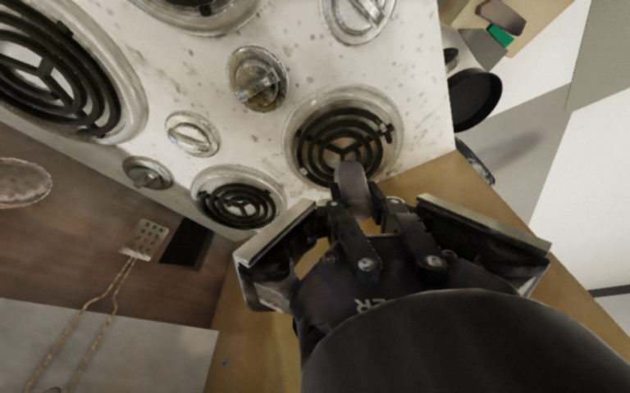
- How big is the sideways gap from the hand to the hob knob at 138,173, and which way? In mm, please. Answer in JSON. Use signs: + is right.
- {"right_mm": -242}
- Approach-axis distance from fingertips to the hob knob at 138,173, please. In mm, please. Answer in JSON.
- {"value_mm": 66}
